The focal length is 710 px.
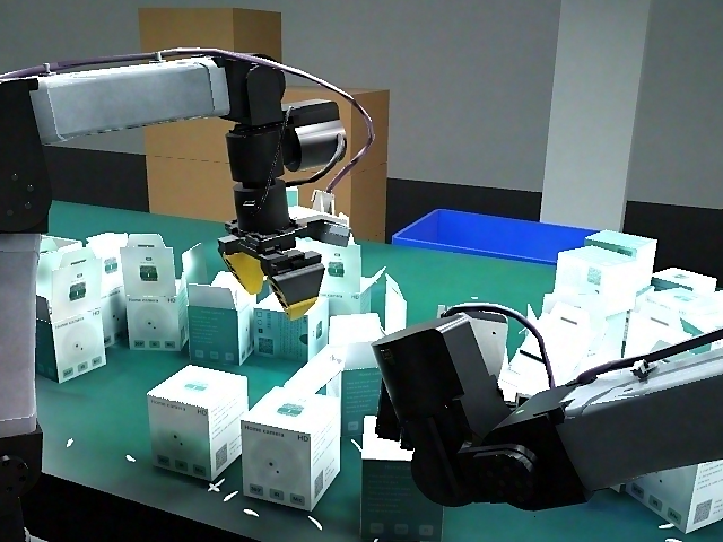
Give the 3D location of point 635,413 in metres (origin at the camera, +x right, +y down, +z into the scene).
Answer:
(0.155, 0.081, 0.403)

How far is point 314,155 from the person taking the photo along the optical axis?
768mm

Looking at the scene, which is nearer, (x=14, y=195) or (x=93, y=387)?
(x=14, y=195)

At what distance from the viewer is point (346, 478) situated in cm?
86.5

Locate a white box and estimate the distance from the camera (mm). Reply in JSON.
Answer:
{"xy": [302, 447], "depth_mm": 780}

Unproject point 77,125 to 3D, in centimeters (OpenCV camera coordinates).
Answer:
(-24.9, -12.7, 62.4)

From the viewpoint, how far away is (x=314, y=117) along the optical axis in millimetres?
766

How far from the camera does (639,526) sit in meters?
0.788

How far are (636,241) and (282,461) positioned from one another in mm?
819

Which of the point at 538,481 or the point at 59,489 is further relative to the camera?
the point at 59,489

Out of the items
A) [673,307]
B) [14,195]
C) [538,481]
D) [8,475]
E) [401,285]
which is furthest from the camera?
[401,285]

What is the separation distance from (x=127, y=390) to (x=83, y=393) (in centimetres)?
6.3

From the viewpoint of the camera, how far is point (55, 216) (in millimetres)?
2111

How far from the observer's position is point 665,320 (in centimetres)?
85.9

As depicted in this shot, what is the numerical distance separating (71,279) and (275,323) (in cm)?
31.9

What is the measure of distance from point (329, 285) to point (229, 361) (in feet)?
0.692

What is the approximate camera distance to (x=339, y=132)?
778 millimetres

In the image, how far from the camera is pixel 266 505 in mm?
811
